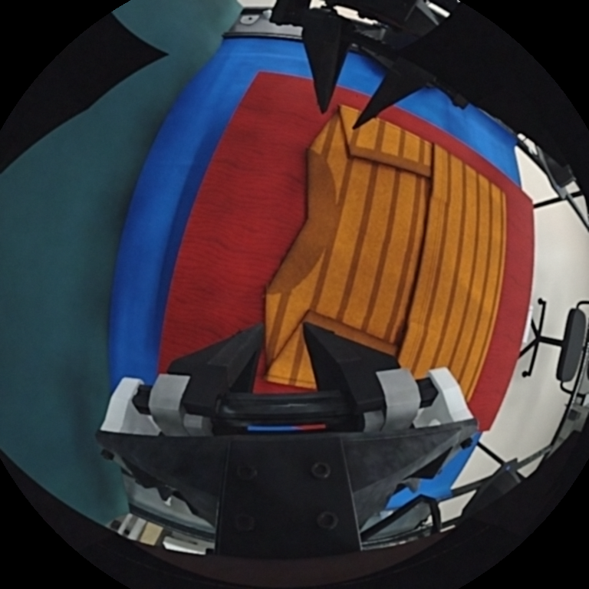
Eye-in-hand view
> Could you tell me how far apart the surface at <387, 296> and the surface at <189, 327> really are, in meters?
0.187
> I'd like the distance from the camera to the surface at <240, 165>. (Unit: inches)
7.8
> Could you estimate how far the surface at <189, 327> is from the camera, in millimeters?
200
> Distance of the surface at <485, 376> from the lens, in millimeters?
222
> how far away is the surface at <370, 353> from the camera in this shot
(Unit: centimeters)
9.4
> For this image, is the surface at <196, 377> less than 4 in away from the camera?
Yes.
